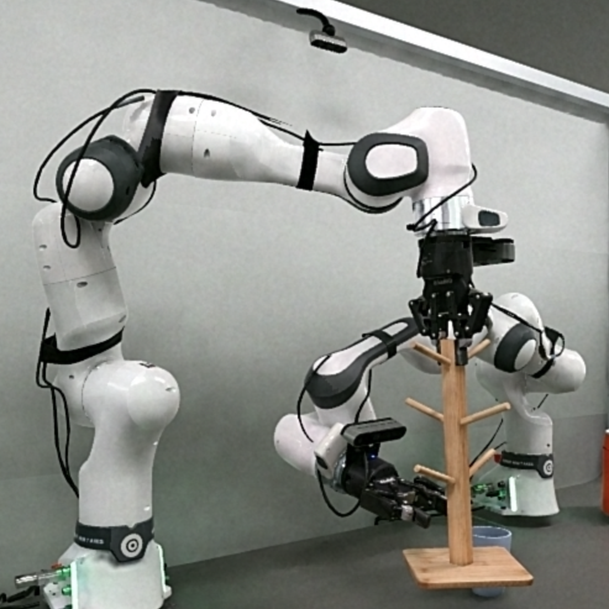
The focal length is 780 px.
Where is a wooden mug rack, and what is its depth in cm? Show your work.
Position in the image: (457, 561)
Edges: (461, 365), (468, 587)
Apparent size = √((468 - 461)² + (587 - 365)²) = 222 px
Actual size ≈ 30.5 cm
Distance = focal length · actual size / apparent size = 780 · 30.5 / 222 = 107.2 cm
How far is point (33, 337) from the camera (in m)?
1.354
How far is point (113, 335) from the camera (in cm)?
119.6
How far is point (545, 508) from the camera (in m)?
1.818
